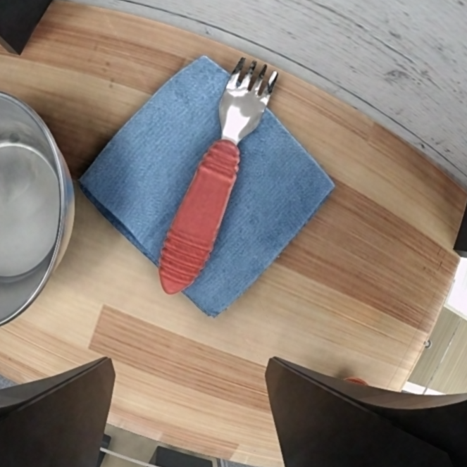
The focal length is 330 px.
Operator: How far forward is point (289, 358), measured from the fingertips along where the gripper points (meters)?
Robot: 0.049 m or so.
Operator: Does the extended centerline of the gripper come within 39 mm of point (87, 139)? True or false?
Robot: false
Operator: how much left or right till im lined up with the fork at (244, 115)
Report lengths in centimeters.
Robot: 3.0 cm to the right or so.
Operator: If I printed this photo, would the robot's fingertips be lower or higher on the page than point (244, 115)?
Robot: In the photo, the robot's fingertips appear lower than point (244, 115).
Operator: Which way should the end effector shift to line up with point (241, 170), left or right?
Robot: It's right for point (241, 170).
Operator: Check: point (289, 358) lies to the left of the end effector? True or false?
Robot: false
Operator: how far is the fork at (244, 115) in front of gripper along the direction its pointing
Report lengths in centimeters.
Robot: Approx. 10.4 cm.
